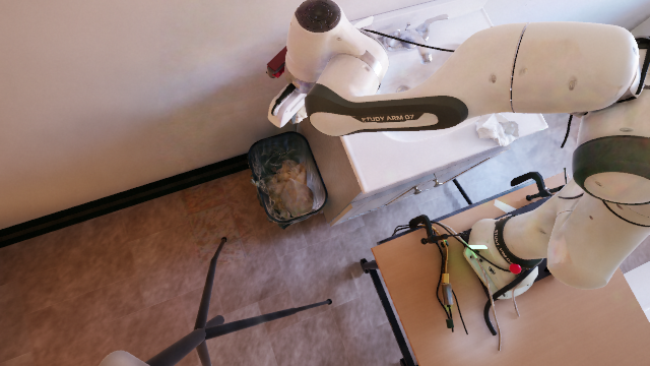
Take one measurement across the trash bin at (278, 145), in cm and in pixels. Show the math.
Physical size ~ 37.4 cm
Edges: (269, 137), (302, 220)
Apparent size = sqrt((302 - 269)**2 + (220 - 137)**2) = 89 px
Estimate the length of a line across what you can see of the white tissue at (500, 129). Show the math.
Physical size ~ 13.3 cm
Edges: (478, 121), (518, 137)
Apparent size = sqrt((518 - 478)**2 + (137 - 121)**2) = 43 px
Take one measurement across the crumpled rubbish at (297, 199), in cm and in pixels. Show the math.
Physical size ~ 14.8 cm
Edges: (282, 191), (311, 206)
Apparent size = sqrt((311 - 282)**2 + (206 - 191)**2) = 33 px
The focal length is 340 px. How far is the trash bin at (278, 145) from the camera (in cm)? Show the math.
Depth = focal length * physical size / apparent size = 340 * 37.4 / 89 = 142.9 cm
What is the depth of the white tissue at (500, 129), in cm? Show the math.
Depth = focal length * physical size / apparent size = 340 * 13.3 / 43 = 105.2 cm
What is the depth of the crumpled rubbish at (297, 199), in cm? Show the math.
Depth = focal length * physical size / apparent size = 340 * 14.8 / 33 = 152.5 cm
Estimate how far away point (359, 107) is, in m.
0.506
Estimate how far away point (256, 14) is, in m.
0.847
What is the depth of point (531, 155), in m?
1.953
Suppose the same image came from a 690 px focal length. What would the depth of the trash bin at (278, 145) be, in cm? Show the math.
Depth = focal length * physical size / apparent size = 690 * 37.4 / 89 = 290.0 cm
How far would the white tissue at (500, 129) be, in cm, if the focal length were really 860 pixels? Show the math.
Depth = focal length * physical size / apparent size = 860 * 13.3 / 43 = 266.0 cm
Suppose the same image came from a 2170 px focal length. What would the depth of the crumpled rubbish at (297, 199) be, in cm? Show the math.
Depth = focal length * physical size / apparent size = 2170 * 14.8 / 33 = 973.2 cm
